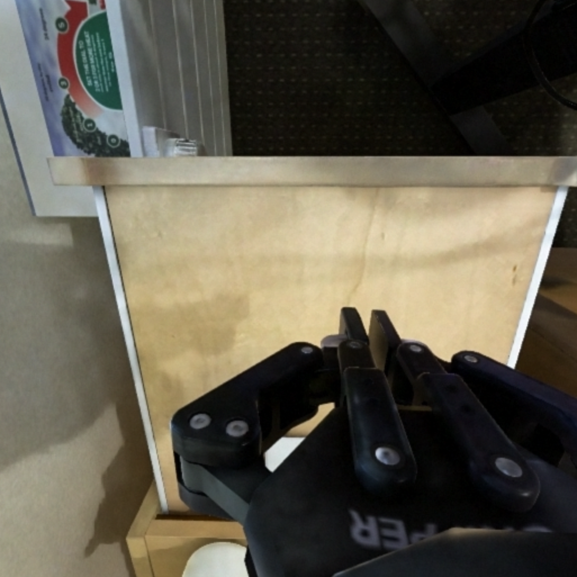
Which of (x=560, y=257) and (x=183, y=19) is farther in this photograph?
(x=560, y=257)

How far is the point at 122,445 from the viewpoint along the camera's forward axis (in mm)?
516

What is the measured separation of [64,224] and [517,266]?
46.7 cm

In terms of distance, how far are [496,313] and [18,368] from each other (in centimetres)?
44.8

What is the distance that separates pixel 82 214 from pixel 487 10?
0.96 metres

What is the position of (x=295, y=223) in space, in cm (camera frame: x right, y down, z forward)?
(0.5, -4.9, 25.8)

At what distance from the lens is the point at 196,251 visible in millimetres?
269

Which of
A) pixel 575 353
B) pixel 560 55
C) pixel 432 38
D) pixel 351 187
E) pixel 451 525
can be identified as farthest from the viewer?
pixel 432 38

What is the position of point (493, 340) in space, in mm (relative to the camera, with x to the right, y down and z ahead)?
(177, 46, 285)

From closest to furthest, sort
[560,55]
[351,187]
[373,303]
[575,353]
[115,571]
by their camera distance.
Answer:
[351,187] < [373,303] < [575,353] < [560,55] < [115,571]

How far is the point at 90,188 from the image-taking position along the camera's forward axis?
0.34 m

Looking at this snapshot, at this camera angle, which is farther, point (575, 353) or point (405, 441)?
point (575, 353)

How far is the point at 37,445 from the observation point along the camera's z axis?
35.1 centimetres

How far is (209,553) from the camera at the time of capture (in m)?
0.31

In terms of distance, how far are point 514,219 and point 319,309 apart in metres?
0.16

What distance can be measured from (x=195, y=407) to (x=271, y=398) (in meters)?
0.02

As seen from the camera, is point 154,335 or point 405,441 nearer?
point 405,441

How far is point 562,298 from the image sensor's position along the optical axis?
55.9 centimetres

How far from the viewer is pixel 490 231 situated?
25.5 centimetres

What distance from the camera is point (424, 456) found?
7.7 centimetres

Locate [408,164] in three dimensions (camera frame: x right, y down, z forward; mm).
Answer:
(85, -86, 239)

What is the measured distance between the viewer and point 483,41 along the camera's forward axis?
79.8cm

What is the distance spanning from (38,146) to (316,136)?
0.68 metres
